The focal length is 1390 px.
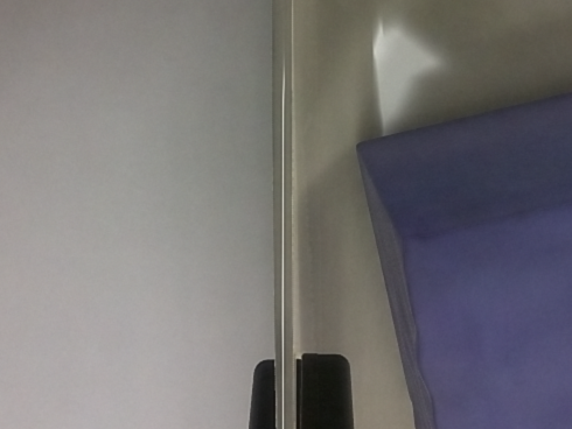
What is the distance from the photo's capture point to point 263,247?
1.035ft

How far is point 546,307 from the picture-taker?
22.8cm

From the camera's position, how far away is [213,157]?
309 millimetres

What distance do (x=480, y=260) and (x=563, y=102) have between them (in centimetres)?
6.0

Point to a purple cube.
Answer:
(524, 350)

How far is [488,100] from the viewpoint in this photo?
277 millimetres

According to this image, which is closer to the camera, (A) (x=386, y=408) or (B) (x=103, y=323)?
(A) (x=386, y=408)

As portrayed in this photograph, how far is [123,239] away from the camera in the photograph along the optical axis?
1.030 ft

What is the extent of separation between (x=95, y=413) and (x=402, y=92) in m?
0.11

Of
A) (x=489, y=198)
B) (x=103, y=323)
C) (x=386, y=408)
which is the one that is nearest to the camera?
(x=489, y=198)

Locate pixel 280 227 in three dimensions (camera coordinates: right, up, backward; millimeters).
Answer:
(-1, -1, -145)

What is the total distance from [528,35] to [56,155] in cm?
10.7

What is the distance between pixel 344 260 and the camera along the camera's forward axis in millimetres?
285

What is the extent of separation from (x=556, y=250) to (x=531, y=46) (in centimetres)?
6.4

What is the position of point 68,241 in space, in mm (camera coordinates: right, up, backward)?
(-49, -6, -314)

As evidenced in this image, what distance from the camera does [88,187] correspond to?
31.0 cm

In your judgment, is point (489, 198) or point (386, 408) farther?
point (386, 408)

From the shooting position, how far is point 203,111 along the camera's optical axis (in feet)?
1.00
